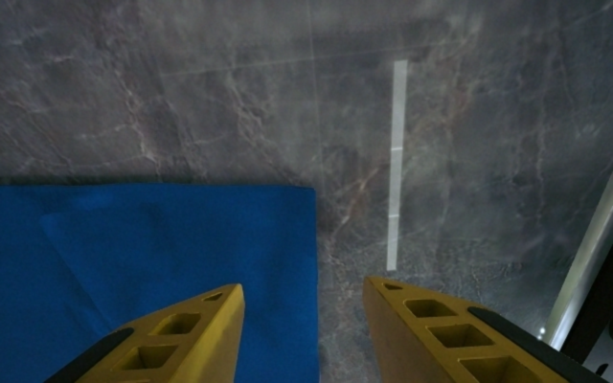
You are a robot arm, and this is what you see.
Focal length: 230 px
<question>Quick one: depth of the point at column 120, row 178, in cm?</question>
<answer>9.3 cm</answer>
<question>Give the 3D distance separating the point at column 518, row 144 and the point at column 120, row 178. Use cm.</question>
<answer>16.5 cm</answer>
<question>Along the viewing direction, how far away is the point at column 518, row 144, in cm?</question>
<answer>9.7 cm</answer>
<question>Quick one: depth of the point at column 419, row 125, in cm?</question>
<answer>9.1 cm</answer>
